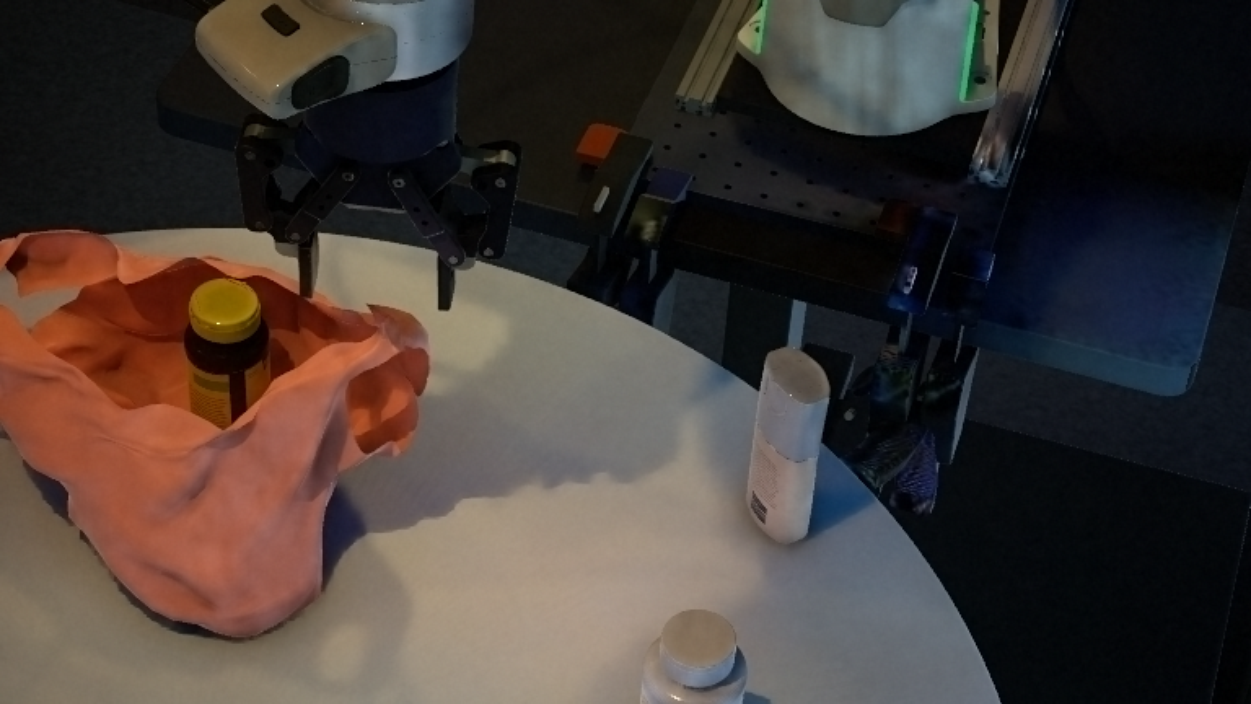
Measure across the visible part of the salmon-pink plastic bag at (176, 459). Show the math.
Actual size ≈ 20.5 cm
Opposite edges: (140, 600), (227, 260)
Size in pixels = sqrt((227 - 140)^2 + (600 - 260)^2) = 351 px
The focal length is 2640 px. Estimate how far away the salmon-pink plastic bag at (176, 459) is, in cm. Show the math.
Distance = focal length * actual size / size in pixels = 2640 * 20.5 / 351 = 154.2 cm
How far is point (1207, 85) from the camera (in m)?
1.92
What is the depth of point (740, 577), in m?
1.54
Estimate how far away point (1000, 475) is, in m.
2.76
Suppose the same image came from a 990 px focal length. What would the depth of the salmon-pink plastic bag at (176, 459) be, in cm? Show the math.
Distance = focal length * actual size / size in pixels = 990 * 20.5 / 351 = 57.8 cm
